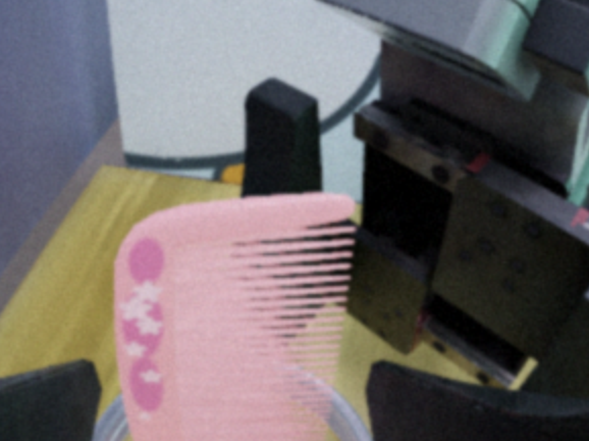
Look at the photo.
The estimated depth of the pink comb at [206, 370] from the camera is 11.9cm.
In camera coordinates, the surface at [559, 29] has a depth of 7.9cm.
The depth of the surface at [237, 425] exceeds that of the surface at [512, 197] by 2.2cm.
